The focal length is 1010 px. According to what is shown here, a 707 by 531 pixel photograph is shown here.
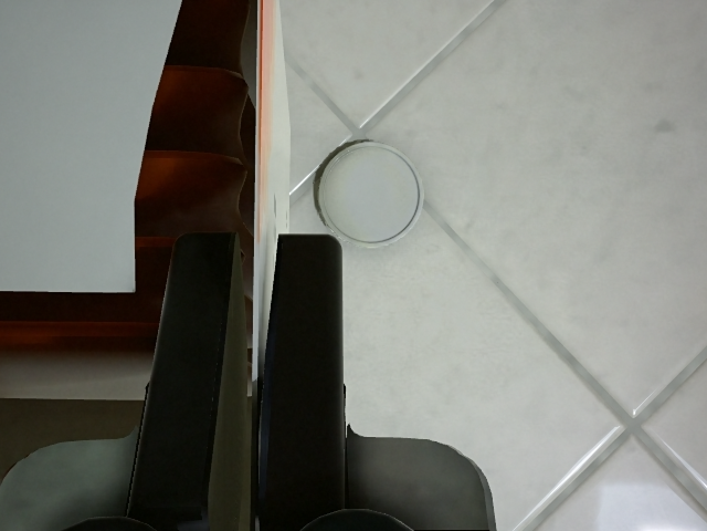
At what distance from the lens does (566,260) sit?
0.913 ft

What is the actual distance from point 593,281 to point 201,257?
7.56 inches

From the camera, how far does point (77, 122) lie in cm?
10.4

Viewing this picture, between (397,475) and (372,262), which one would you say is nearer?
(397,475)

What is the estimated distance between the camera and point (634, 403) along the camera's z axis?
279mm

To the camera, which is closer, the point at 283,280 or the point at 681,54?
the point at 283,280

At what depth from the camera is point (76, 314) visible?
0.14 metres

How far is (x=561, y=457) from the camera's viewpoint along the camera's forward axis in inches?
10.90

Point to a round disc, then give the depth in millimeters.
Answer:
[363,190], 272 millimeters

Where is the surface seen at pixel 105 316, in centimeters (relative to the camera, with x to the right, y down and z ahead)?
(-3.6, 0.7, 14.7)

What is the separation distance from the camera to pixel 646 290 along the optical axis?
0.28 metres

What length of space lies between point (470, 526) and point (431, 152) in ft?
0.66

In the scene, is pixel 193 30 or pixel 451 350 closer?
pixel 193 30

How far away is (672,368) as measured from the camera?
279mm

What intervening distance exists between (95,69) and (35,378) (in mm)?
47

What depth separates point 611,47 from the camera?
28.0cm

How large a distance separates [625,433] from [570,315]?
0.04 meters

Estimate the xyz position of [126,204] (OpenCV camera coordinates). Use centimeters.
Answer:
(-2.4, -0.6, 10.5)
